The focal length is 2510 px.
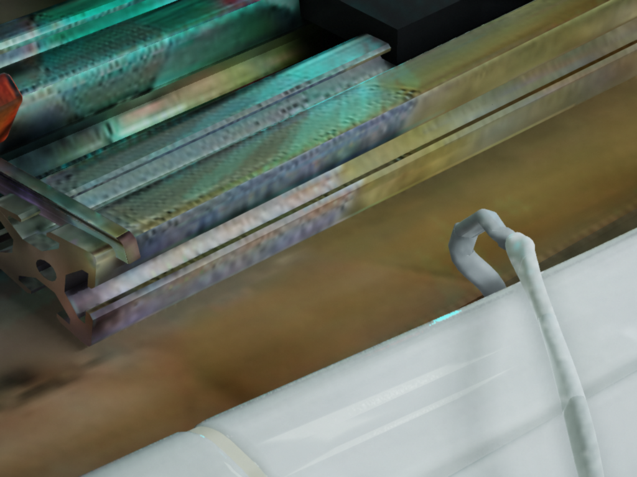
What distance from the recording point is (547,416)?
0.479 meters

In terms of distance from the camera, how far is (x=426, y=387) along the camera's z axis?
0.483 metres

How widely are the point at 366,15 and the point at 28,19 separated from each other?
0.107m

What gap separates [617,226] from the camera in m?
0.796

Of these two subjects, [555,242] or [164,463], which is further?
[555,242]

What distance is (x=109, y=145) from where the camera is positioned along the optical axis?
31.19 inches

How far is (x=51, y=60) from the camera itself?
776 mm

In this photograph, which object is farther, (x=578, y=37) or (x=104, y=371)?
(x=578, y=37)

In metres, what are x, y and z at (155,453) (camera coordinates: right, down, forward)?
(-0.030, 0.040, 0.464)

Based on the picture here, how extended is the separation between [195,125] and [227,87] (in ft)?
0.229

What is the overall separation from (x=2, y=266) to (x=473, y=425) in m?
0.298

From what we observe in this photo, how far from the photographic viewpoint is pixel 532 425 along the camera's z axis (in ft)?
1.564

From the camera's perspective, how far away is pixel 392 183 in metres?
0.785

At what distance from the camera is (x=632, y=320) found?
19.86 inches

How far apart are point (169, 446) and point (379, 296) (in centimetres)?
29.4

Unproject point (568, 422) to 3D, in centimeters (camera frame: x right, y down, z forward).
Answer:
(4.5, 3.3, 45.2)

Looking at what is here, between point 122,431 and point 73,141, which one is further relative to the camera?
point 73,141

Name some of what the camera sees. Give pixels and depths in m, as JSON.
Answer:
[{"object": "power cord", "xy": [572, 399], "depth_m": 0.454}]
